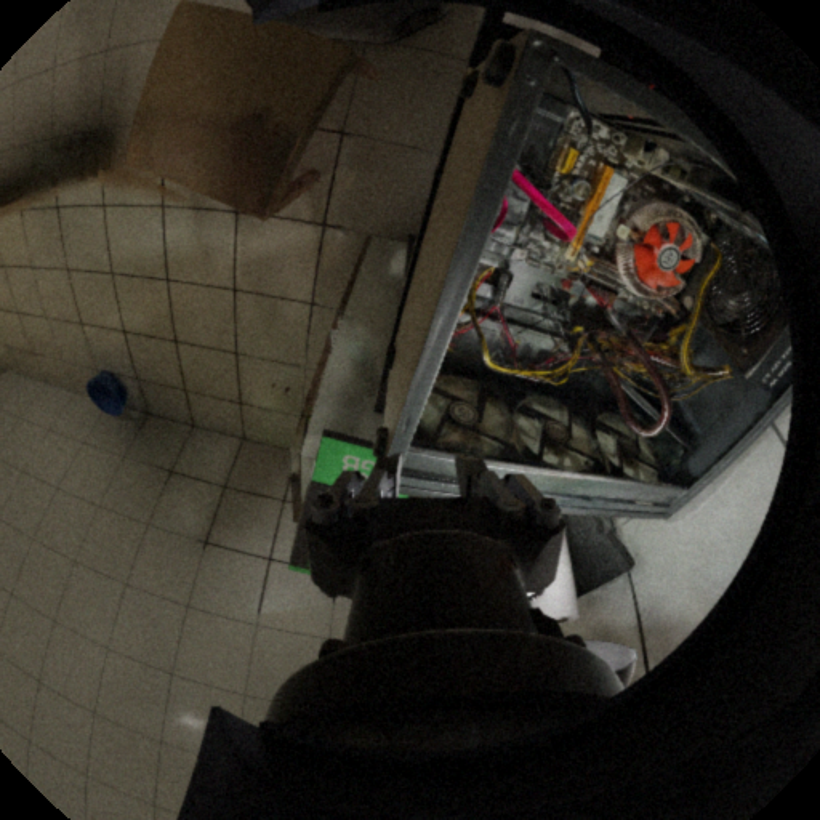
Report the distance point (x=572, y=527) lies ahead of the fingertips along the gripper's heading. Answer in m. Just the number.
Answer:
0.265
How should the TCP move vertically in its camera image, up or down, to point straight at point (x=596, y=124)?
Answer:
up
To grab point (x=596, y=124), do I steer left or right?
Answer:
right
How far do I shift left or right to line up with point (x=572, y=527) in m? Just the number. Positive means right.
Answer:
+0.242
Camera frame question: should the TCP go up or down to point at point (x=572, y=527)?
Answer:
down
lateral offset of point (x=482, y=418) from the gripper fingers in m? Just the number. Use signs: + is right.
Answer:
+0.064
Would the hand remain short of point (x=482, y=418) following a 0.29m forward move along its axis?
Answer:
No.
